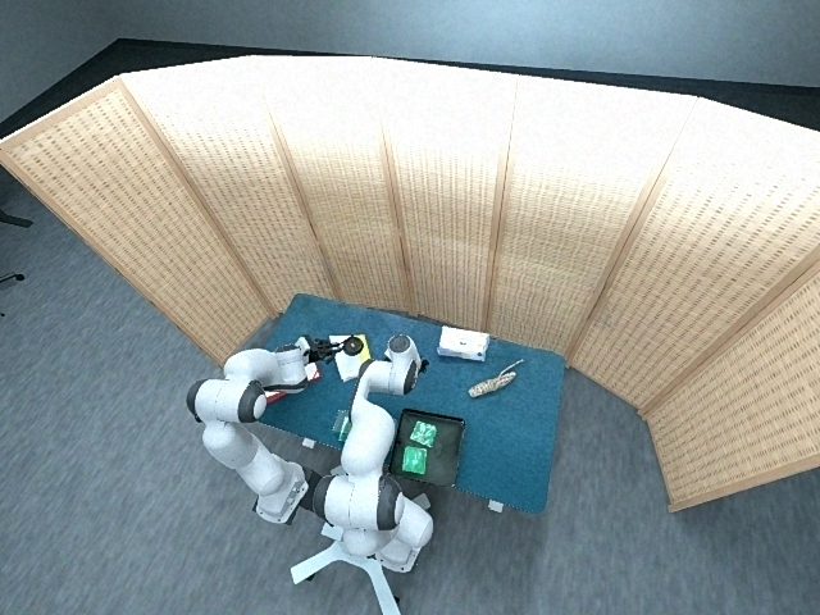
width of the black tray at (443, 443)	0.27m
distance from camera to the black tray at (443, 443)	1.66m
